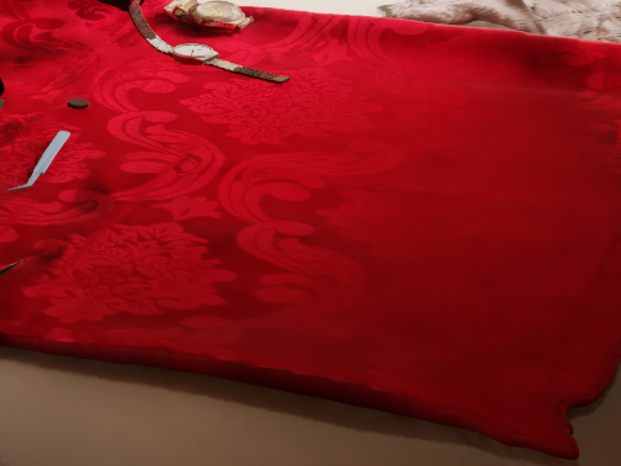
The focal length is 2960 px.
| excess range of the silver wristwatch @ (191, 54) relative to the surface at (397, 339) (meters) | 0.53 |
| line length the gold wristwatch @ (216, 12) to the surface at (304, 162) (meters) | 0.33 |
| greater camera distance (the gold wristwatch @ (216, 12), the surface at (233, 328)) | gold wristwatch @ (216, 12) |
